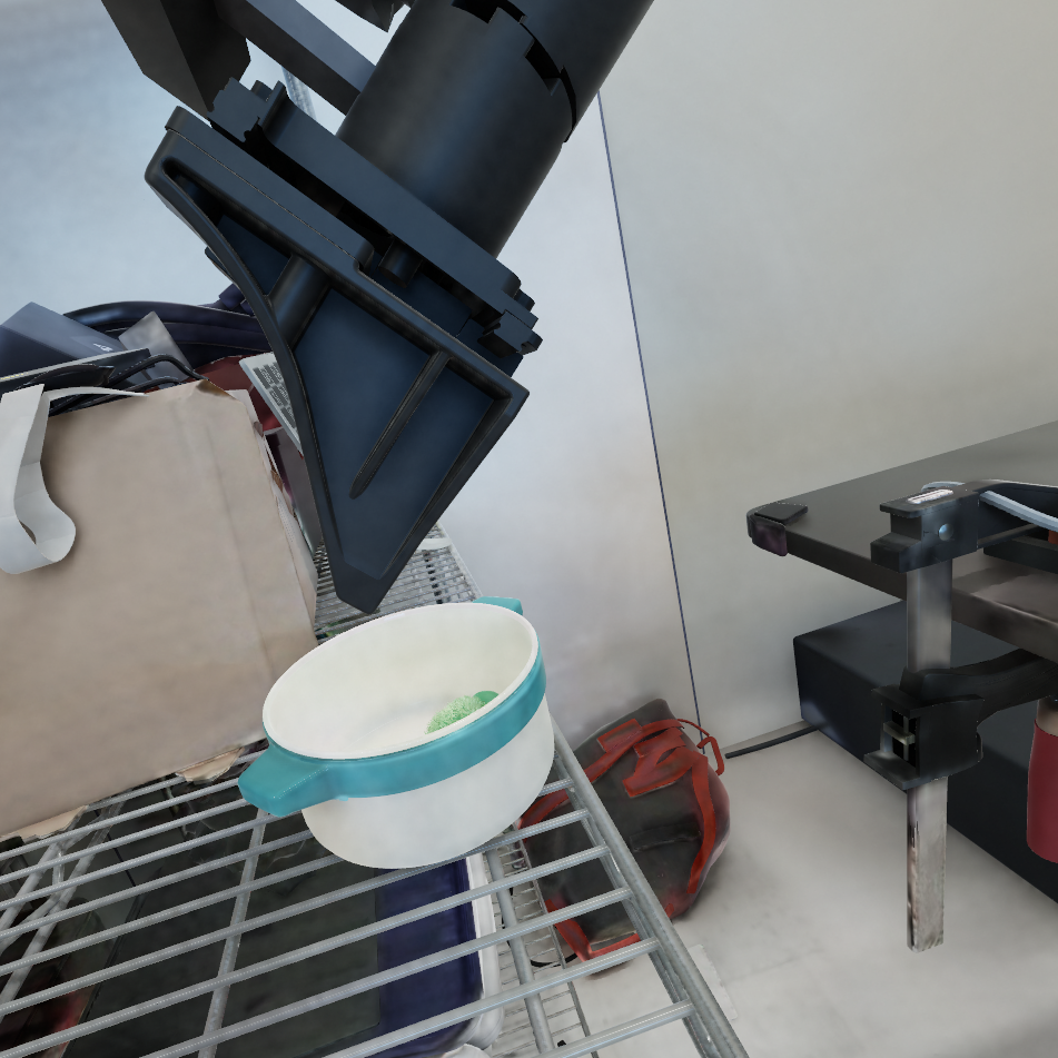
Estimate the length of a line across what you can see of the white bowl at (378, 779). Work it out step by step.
Physical size ≈ 12.0 cm
Edge pixels: (250, 764), (549, 715)
Size in pixels = sqrt((549 - 250)^2 + (764 - 715)^2) = 303 px
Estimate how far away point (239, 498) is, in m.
0.365
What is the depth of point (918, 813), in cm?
29.5
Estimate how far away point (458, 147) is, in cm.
15.5
